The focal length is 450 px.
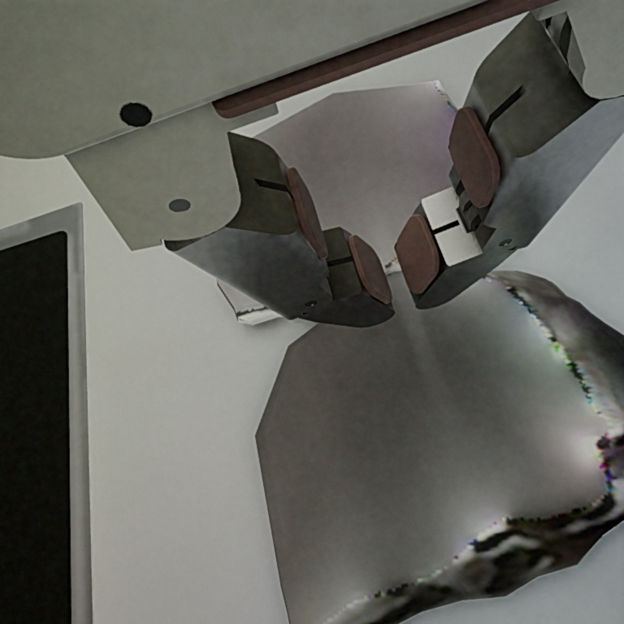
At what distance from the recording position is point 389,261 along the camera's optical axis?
0.262 metres

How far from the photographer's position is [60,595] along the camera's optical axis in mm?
247

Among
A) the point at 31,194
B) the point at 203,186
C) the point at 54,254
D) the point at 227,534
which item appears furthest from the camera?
the point at 31,194

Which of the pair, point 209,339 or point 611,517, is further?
point 209,339

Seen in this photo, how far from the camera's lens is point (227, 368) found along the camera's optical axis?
0.279 meters

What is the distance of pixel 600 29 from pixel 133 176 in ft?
0.316

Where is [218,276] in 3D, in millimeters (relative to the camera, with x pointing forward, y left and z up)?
(139, 29, 11)

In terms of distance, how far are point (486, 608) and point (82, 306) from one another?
302mm

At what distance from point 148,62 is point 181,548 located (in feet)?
0.808

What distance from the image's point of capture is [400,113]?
303 mm

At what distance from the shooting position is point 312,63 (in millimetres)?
77

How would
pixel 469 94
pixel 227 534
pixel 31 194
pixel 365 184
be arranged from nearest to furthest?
pixel 469 94
pixel 227 534
pixel 365 184
pixel 31 194

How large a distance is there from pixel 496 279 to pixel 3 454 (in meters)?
0.322

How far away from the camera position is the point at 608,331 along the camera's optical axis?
0.229 meters

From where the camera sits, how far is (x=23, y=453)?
284 mm

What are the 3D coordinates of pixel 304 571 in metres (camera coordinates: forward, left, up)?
(0.214, 0.004, -0.124)

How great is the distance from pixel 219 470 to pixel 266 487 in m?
0.036

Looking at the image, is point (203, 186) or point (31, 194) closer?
point (203, 186)

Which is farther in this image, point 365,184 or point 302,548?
point 365,184

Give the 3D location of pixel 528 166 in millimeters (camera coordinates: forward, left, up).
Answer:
(125, -60, 40)

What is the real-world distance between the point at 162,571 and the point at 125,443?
0.248 ft

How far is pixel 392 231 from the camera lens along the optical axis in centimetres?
26.9

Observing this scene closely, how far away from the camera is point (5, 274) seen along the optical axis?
0.345 metres
